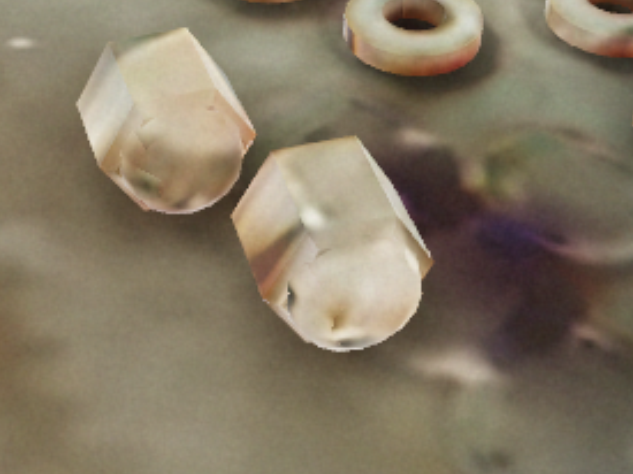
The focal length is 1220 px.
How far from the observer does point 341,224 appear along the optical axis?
12.4 cm

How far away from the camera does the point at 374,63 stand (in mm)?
171

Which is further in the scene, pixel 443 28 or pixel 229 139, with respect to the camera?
pixel 443 28

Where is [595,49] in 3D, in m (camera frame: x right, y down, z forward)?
(0.040, -0.027, 0.175)

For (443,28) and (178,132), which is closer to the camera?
(178,132)

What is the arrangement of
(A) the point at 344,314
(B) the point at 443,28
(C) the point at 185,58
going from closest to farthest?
(A) the point at 344,314
(C) the point at 185,58
(B) the point at 443,28

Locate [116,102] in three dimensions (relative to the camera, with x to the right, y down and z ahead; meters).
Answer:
(-0.023, -0.016, 0.141)

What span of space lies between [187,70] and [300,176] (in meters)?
0.023

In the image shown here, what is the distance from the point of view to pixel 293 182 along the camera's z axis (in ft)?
0.421

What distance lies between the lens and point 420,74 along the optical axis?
17.0 centimetres

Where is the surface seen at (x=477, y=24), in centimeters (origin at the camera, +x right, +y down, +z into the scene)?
(2.3, -3.0, 17.3)

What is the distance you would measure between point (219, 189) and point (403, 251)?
27 mm

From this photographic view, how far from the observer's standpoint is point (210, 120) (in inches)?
5.48

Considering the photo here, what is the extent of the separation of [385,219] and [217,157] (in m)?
0.025

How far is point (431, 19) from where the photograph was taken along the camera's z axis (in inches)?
7.07

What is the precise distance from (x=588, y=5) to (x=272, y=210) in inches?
2.84

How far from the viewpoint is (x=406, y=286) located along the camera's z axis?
125mm

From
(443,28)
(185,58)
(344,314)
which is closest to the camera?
(344,314)

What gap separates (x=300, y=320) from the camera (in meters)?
0.126

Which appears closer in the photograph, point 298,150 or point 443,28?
point 298,150

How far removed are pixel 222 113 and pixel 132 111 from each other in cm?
1.1

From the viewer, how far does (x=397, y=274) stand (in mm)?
124

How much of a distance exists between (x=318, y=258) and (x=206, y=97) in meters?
0.028
